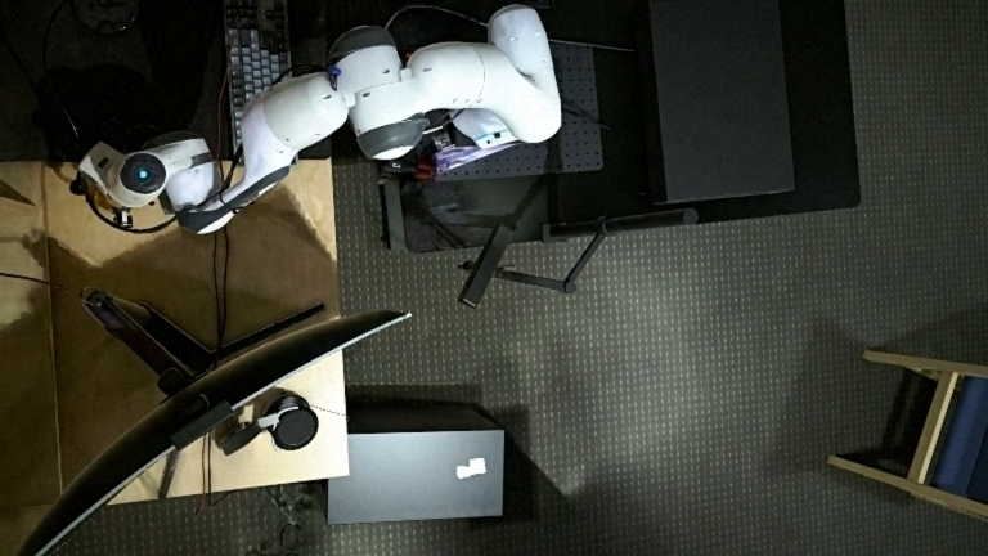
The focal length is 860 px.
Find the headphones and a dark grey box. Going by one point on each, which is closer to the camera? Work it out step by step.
Headphones: at (279, 413), depth ≈ 176.8 cm
Dark grey box: at (740, 71), depth ≈ 211.1 cm
Depths: 176.8 < 211.1
Closer: headphones
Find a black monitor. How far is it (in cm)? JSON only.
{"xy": [264, 363], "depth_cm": 137.7}
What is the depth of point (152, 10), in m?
1.794
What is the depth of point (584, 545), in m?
2.901
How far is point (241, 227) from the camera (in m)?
1.851
